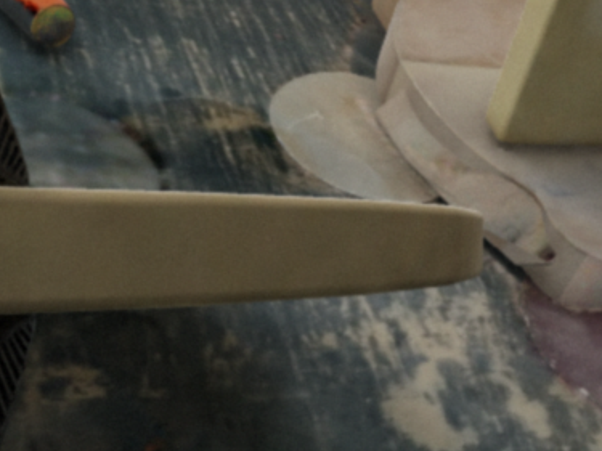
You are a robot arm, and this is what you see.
Lining the jaws up with the whitish sanding disc at [331, 122] requires a translation of 0.021m right and 0.072m up.
The gripper's remaining advance to be level with the whitish sanding disc at [331, 122] is 0.396m.
